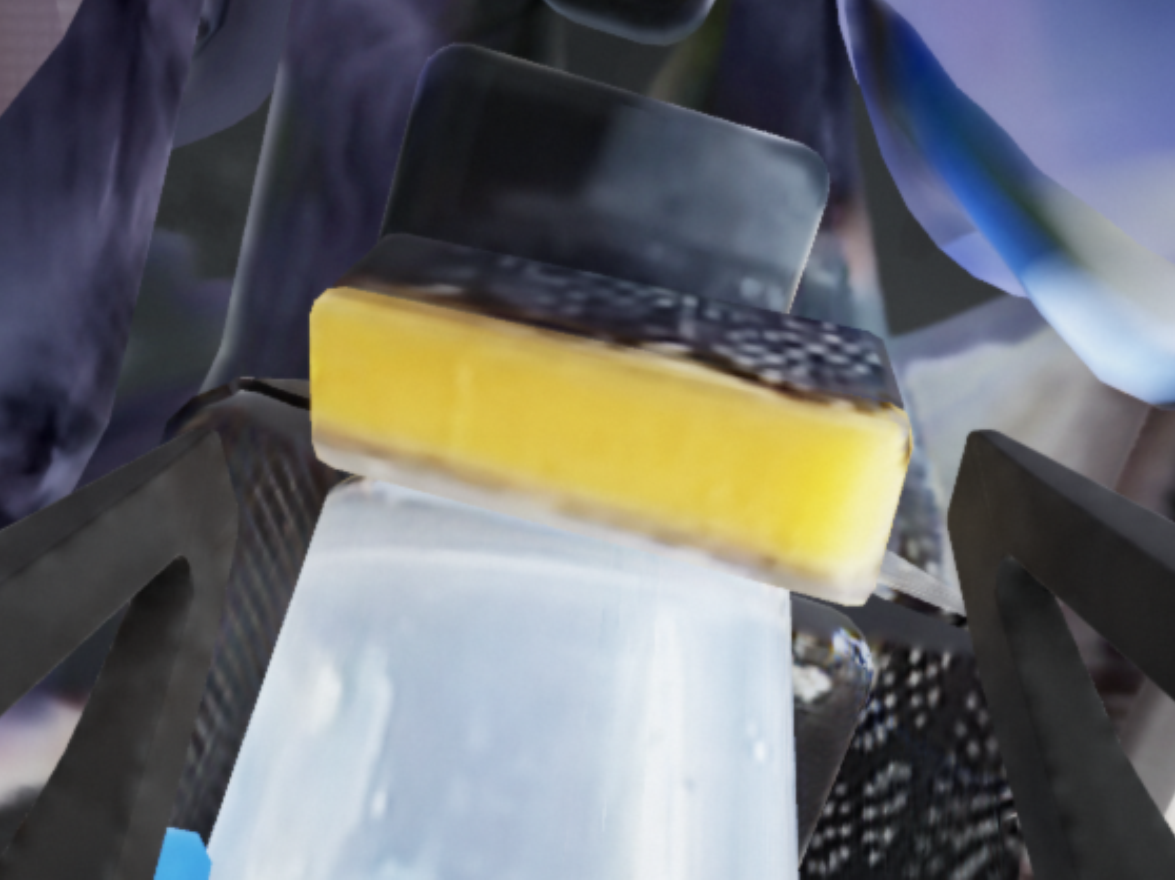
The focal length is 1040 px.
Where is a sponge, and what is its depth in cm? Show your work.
Position in the image: (510, 375)
Edge pixels: (309, 321), (903, 480)
Size in the image = sqrt((903 - 309)^2 + (480 - 321)^2) = 615 px
Physical size ≈ 7.2 cm
Depth = focal length * physical size / size in the image = 1040 * 7.2 / 615 = 12.2 cm
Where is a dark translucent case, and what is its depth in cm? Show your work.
Position in the image: (712, 184)
Edge pixels: (402, 137), (813, 239)
Size in the image = sqrt((813 - 402)^2 + (239 - 137)^2) = 423 px
Physical size ≈ 5.9 cm
Depth = focal length * physical size / size in the image = 1040 * 5.9 / 423 = 14.5 cm
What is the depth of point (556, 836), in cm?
11.9
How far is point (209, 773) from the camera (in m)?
0.191
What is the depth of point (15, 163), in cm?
11.5
